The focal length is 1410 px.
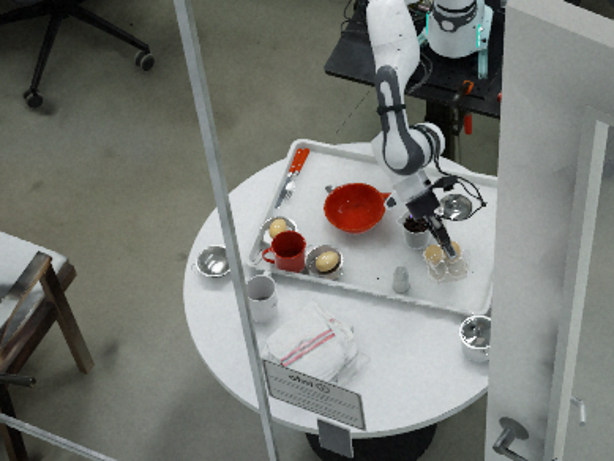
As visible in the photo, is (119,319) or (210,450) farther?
(119,319)

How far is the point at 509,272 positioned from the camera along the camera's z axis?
2610 mm

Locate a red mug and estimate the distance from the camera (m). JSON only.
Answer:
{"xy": [286, 258], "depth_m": 3.576}

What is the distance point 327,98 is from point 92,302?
112.7 centimetres

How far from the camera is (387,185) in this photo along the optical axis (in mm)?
3801

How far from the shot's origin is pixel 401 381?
3.433 meters

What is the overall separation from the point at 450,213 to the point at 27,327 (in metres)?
1.257

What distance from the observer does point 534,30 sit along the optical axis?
2.100m

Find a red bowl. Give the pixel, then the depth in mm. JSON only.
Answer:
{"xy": [348, 212], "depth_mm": 3750}

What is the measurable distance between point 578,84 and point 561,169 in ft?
0.693

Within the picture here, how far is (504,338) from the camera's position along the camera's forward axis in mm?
2791

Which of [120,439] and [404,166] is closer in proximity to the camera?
[404,166]

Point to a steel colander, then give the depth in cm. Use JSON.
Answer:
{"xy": [213, 259], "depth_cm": 368.6}

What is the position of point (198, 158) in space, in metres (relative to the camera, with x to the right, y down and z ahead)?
(-0.375, -0.248, 4.865)

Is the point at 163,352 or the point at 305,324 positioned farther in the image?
the point at 163,352

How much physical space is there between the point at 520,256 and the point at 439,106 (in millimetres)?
1500

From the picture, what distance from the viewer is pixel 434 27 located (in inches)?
151.76

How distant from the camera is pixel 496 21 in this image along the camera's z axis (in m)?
3.994

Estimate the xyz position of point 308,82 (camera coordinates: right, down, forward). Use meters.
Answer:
(0.006, -0.527, 5.039)

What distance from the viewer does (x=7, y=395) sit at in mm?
3961
